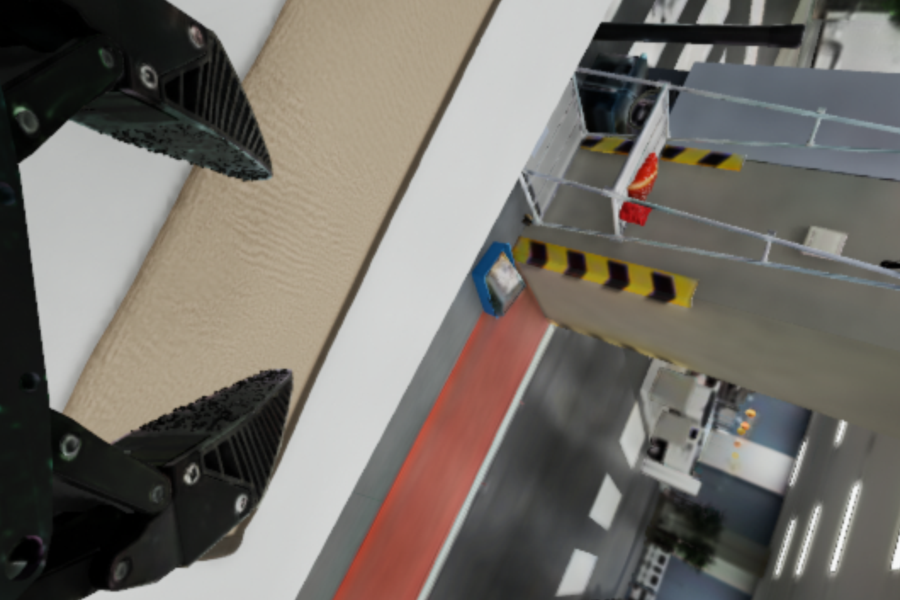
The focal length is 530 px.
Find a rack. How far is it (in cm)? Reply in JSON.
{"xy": [549, 177], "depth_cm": 201.1}
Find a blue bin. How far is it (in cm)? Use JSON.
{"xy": [476, 272], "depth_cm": 215.9}
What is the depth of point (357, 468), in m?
0.513
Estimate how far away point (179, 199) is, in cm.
29.2
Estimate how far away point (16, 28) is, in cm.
9.0
